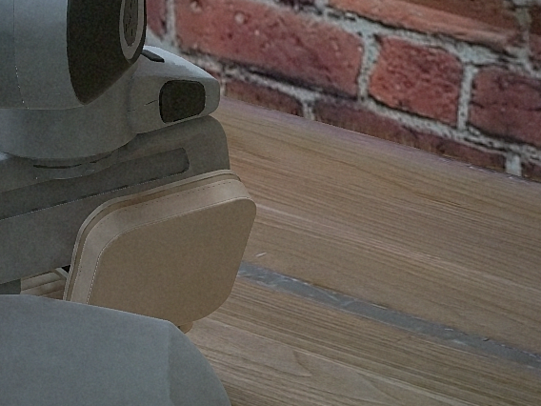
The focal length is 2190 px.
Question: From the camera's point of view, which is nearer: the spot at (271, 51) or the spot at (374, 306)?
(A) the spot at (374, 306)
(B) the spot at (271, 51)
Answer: (A)

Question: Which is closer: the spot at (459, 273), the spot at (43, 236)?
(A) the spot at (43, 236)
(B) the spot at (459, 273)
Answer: (A)

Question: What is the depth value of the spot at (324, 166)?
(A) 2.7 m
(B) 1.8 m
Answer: (B)

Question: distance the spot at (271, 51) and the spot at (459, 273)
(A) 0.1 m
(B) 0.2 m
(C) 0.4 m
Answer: (C)

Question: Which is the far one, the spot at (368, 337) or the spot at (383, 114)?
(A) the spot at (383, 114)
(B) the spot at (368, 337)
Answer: (A)

